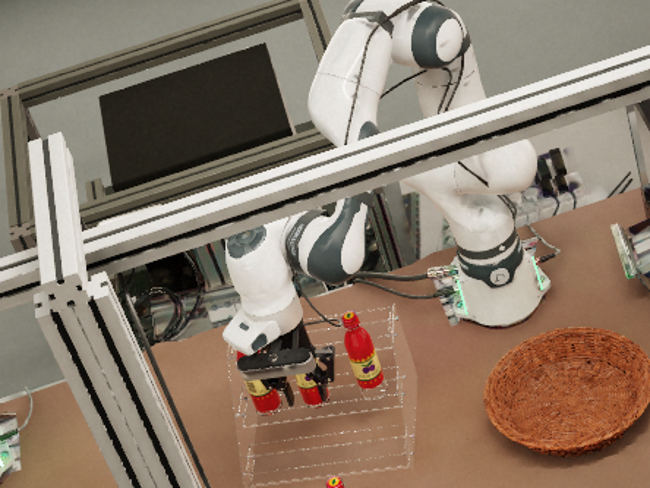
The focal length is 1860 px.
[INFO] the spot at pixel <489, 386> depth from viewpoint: 3.26 metres.
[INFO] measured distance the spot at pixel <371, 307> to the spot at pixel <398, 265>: 0.49 metres.
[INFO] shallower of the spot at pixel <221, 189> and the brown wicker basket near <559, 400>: The spot at pixel <221, 189>.
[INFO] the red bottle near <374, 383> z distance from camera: 3.25 metres.
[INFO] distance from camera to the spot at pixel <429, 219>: 4.73 metres.
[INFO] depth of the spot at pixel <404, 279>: 3.54 metres.
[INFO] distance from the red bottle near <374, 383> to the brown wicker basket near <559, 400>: 0.32 metres.
